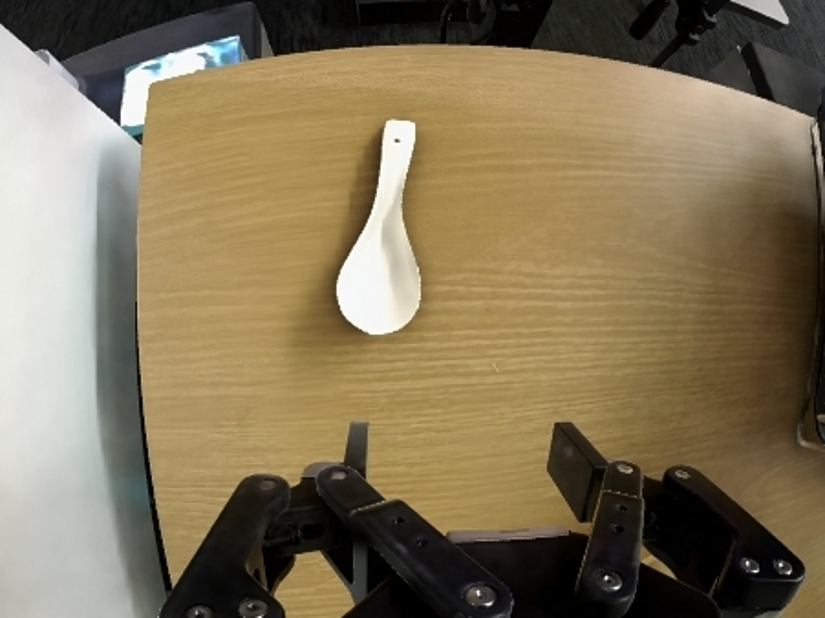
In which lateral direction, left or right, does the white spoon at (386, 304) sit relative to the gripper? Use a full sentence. Measured against the claw, the white spoon at (386, 304) lies left.
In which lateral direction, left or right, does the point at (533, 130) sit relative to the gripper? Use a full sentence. Measured against the claw, the point at (533, 130) lies right.
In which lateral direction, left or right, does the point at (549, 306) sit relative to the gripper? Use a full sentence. Measured against the claw, the point at (549, 306) lies right.
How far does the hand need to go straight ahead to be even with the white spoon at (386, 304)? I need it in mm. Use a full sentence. The axial distance from the jaws to the white spoon at (386, 304) is 91 millimeters.
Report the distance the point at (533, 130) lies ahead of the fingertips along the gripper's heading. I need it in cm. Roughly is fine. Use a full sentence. Ignoring sideways offset, the point at (533, 130) is ahead of the fingertips along the gripper's pointing direction by 13 centimeters.
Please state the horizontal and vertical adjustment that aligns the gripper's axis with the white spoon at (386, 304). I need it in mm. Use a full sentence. In the gripper's own frame, pointing the fingers straight at the white spoon at (386, 304) calls for a shift of 29 millimeters left and 37 millimeters up.
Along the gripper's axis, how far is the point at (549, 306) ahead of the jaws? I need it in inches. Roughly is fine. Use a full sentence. Looking down the gripper's axis, the fingertips are behind the point at (549, 306) by 4 inches.
